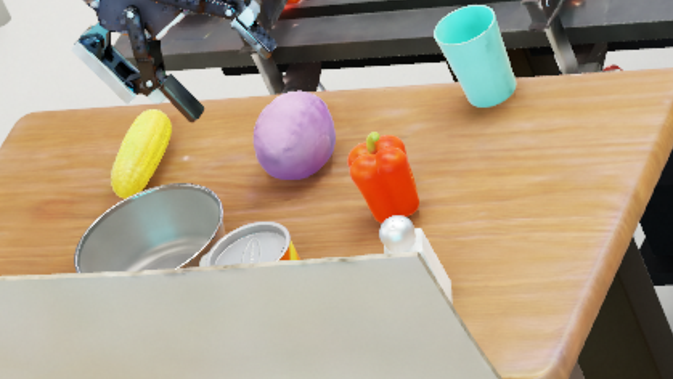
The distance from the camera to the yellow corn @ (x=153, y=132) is 3.3 m.
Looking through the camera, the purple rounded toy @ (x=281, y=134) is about 3.2 m away.
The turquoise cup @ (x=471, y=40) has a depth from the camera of 3.2 m.
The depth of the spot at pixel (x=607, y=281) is 3.0 m.
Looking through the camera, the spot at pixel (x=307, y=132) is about 3.2 m away.
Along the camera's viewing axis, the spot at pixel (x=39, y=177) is 3.4 m out.
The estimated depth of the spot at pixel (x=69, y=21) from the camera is 5.1 m.
